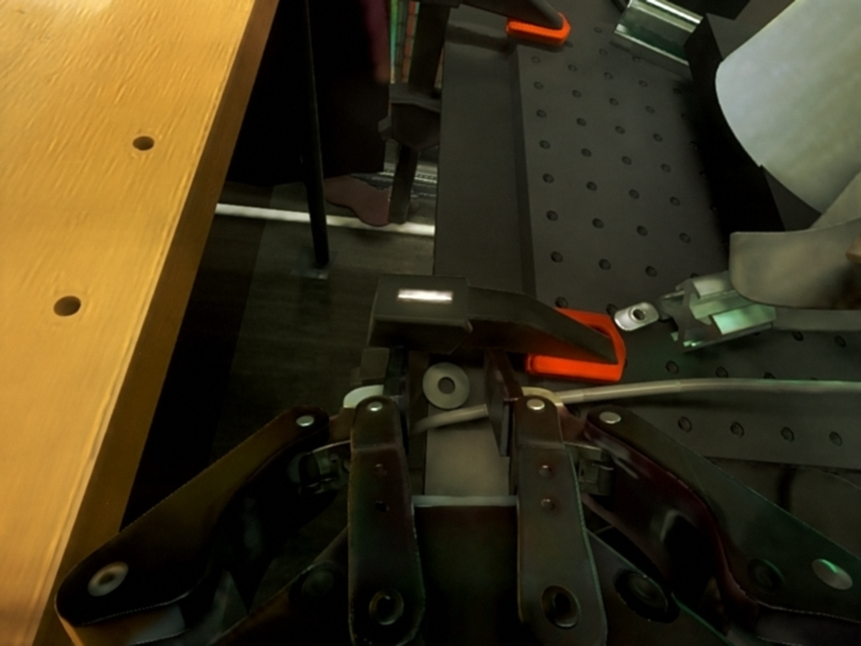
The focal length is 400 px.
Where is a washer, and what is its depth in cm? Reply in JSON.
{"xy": [449, 400], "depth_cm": 16.5}
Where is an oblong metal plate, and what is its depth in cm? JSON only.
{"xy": [643, 308], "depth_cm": 18.9}
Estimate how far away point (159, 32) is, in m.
0.206
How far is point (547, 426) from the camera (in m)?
0.101
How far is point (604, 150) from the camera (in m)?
0.235
